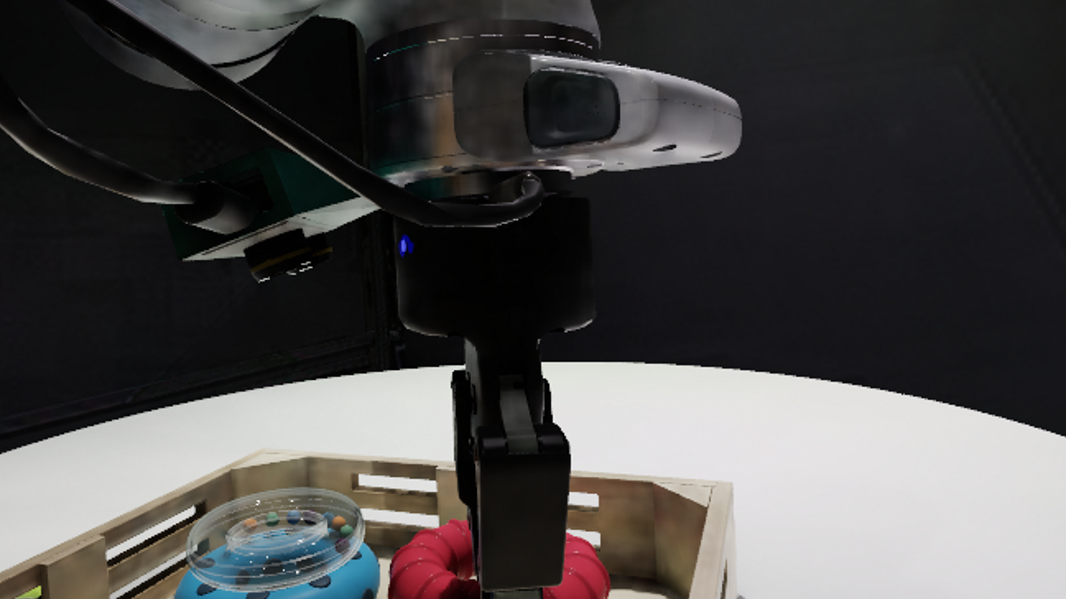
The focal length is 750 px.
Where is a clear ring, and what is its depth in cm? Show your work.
Pixel: (217, 545)
Opposite edges: (186, 554), (364, 524)
Span in pixels = sqrt((364 - 186)**2 + (554 - 524)**2) = 181 px
Actual span ~ 8.0 cm
Distance = focal length * actual span / span in pixels = 750 * 8.0 / 181 = 33.1 cm
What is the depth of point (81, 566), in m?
0.336
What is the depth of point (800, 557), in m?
0.402
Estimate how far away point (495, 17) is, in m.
0.243
